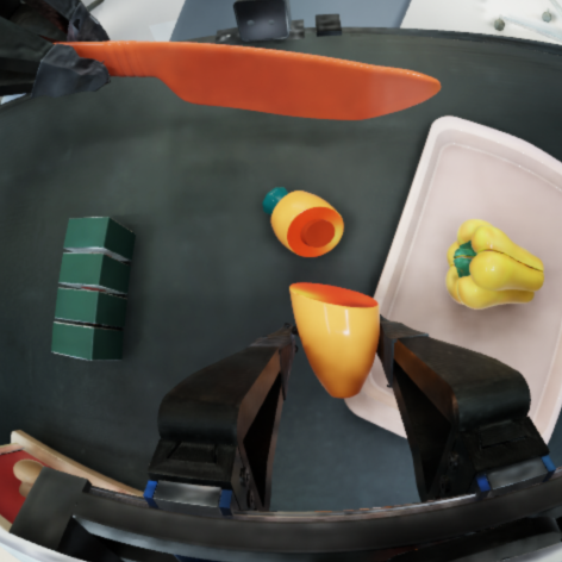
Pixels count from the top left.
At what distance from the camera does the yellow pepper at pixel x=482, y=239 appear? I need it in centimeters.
17.1 centimetres
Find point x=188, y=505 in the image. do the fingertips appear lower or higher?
higher
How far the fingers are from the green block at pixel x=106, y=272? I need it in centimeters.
15.2 centimetres
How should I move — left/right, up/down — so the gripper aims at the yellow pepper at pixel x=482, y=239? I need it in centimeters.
right 7.9 centimetres and up 2.7 centimetres
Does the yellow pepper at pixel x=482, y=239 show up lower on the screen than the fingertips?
no
